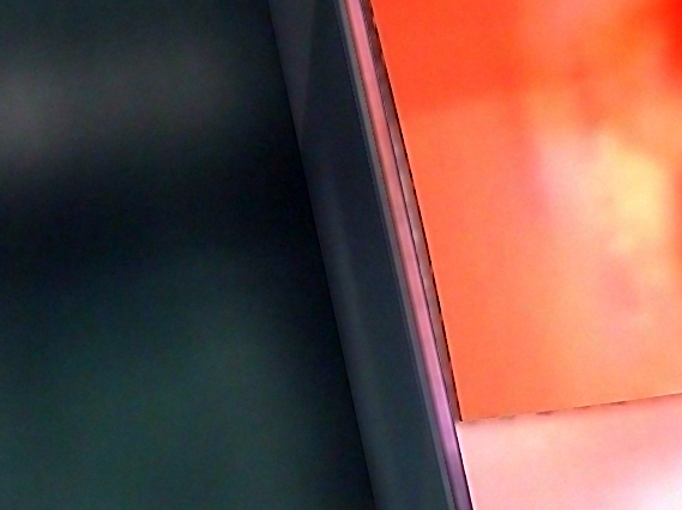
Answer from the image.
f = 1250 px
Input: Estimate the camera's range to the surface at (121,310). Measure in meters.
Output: 0.875 m.
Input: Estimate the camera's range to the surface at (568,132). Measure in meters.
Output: 0.711 m.
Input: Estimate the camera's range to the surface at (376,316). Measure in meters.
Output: 0.638 m.
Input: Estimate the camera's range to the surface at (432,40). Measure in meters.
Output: 0.706 m.
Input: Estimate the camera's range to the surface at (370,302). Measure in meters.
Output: 0.651 m.
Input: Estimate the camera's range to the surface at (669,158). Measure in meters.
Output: 0.717 m.
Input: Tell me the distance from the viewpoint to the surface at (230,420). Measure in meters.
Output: 0.879 m.
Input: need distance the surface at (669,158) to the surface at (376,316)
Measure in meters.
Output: 0.207 m.
